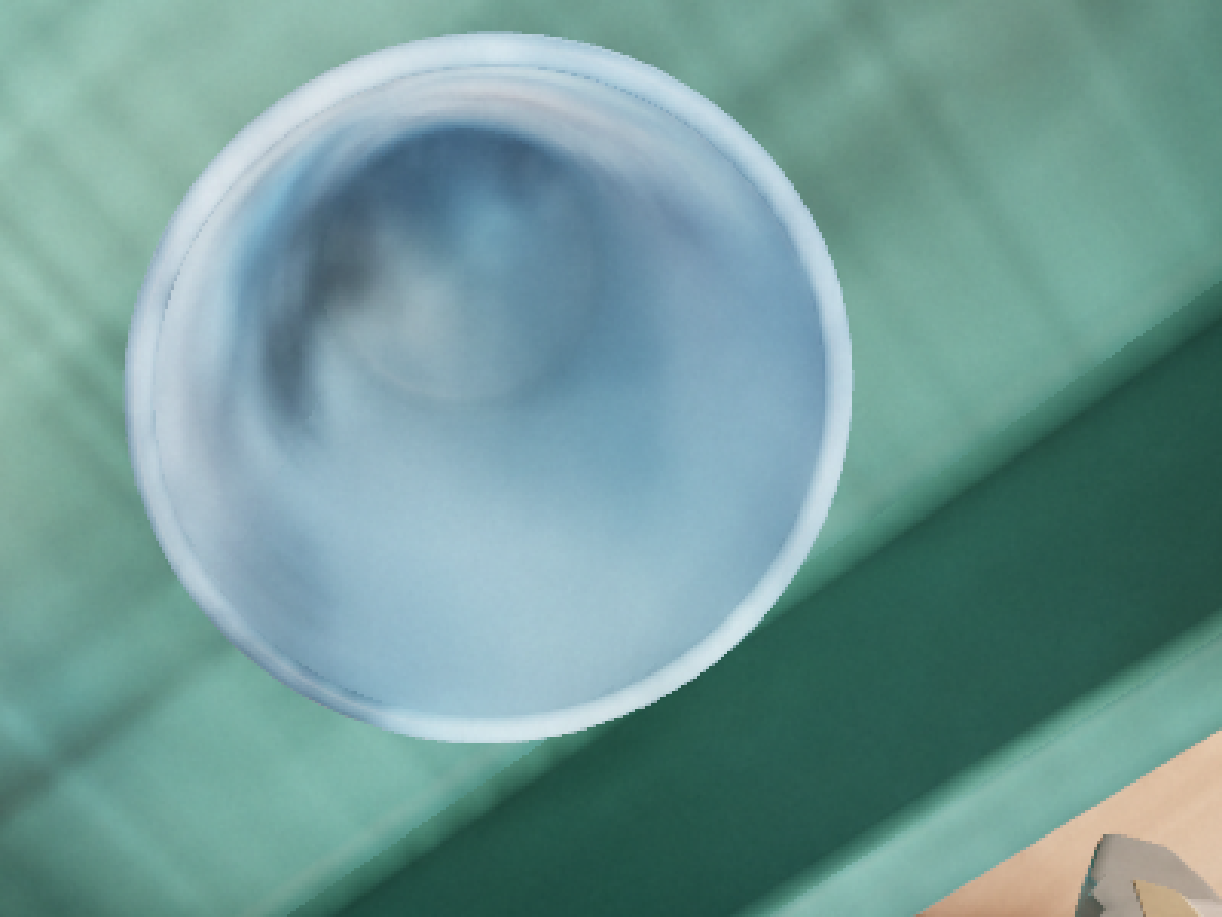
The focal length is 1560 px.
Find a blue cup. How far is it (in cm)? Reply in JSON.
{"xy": [371, 469], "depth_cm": 22.8}
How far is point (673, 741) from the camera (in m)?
0.252
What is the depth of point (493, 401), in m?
0.250
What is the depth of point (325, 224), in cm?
23.6
